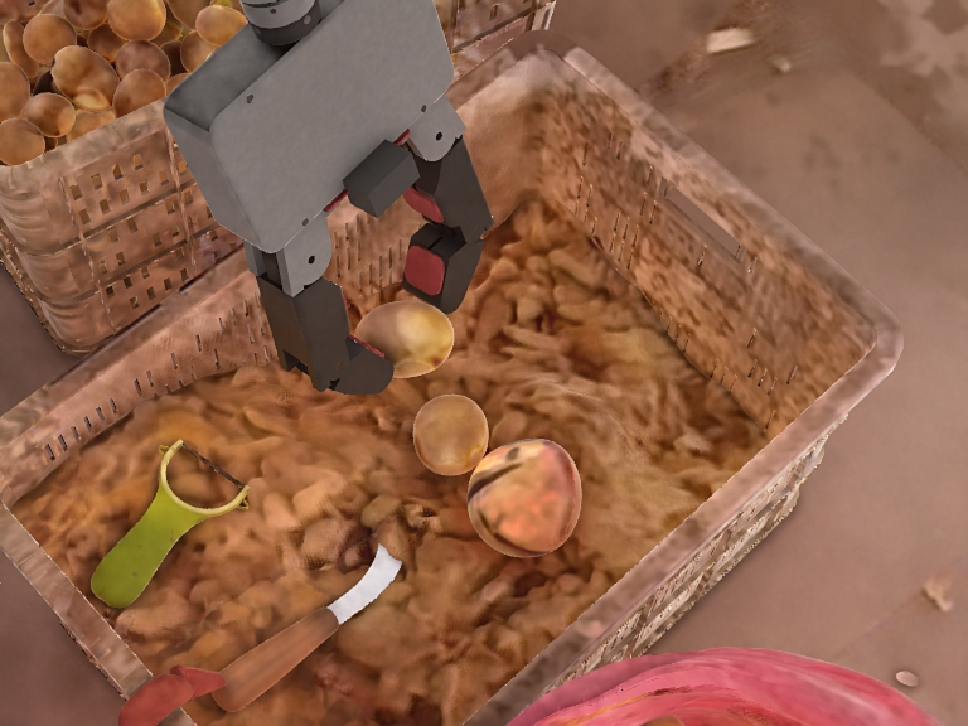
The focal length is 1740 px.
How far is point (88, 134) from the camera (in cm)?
117.7
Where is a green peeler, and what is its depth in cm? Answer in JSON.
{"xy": [167, 522], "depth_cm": 113.1}
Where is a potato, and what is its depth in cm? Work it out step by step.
Location: (420, 353)
Edge pixels: (380, 305), (438, 365)
Size in the image = √((438 − 380)² + (365 − 305)²) = 83 px
True size ≈ 6.2 cm
Distance from the camera = focal length × true size / size in the image = 1740 × 6.2 / 83 = 130.0 cm
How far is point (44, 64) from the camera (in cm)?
155.2
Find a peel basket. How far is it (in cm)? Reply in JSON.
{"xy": [562, 141], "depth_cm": 132.9}
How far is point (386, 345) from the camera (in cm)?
120.3
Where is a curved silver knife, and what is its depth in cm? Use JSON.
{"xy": [247, 677], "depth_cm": 108.6}
